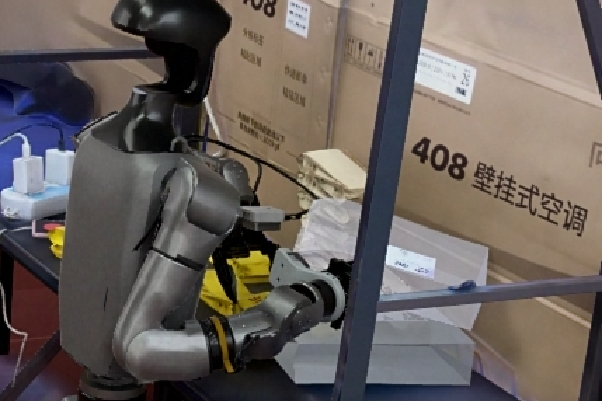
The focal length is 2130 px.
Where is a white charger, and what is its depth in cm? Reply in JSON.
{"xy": [32, 181], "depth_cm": 334.6}
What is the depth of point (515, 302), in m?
2.787
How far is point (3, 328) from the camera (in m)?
4.857
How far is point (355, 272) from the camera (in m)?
2.368
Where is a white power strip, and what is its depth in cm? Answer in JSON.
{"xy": [23, 209], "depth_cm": 333.3}
